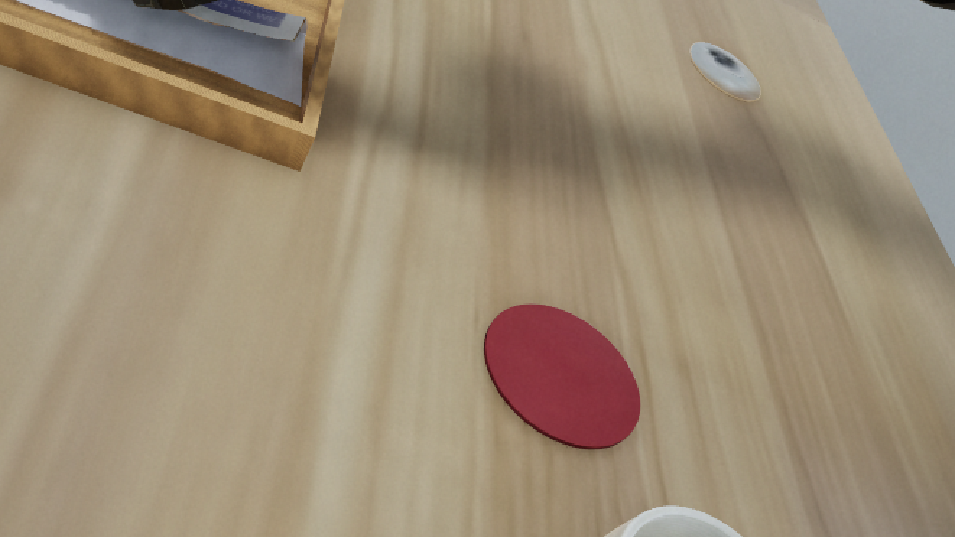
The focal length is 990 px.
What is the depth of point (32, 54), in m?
0.49
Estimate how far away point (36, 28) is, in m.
0.48
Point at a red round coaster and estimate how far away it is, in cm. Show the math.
Pixel: (556, 390)
Edge pixels: (499, 314), (624, 438)
Apparent span = √((624 - 499)² + (438 - 314)²) = 176 px
Real span ≈ 8.9 cm
Distance = focal length × real span / apparent span = 990 × 8.9 / 176 = 50.1 cm
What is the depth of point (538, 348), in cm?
51.1
